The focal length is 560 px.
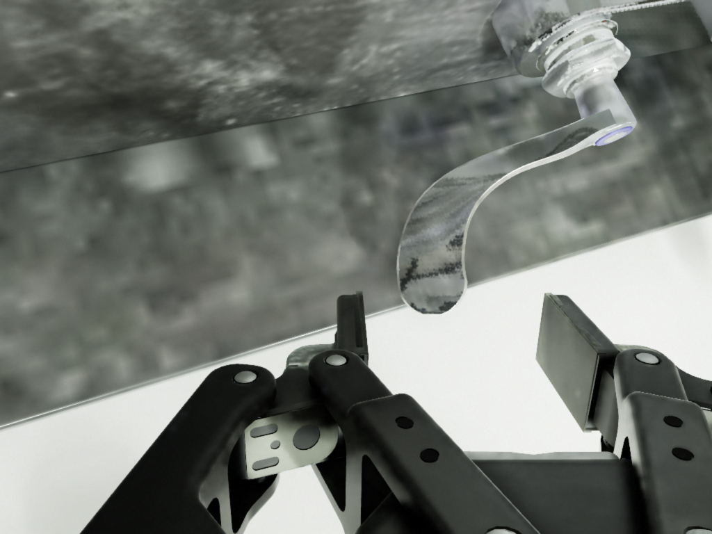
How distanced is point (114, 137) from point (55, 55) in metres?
0.059

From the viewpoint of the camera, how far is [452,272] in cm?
22.8

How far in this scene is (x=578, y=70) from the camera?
0.714ft

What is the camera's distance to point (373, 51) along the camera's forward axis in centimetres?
23.1

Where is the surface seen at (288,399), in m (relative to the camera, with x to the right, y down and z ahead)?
(-0.014, 0.027, 0.116)

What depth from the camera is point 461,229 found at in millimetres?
229

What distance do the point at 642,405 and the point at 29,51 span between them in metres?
0.188

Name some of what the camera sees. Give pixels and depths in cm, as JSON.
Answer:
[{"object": "faucet handle", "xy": [605, 107], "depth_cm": 21.8}]

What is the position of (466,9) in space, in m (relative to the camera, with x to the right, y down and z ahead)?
(0.044, -0.102, 0.223)

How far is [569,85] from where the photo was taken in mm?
225

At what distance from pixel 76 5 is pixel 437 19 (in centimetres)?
13.1

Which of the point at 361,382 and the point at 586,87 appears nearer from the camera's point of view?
the point at 361,382

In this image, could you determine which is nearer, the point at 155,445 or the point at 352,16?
the point at 155,445

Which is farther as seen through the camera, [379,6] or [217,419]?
[379,6]

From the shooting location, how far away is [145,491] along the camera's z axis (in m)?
0.083

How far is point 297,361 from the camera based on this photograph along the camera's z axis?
0.130 meters

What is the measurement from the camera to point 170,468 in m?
0.088

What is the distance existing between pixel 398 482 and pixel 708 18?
0.260 m
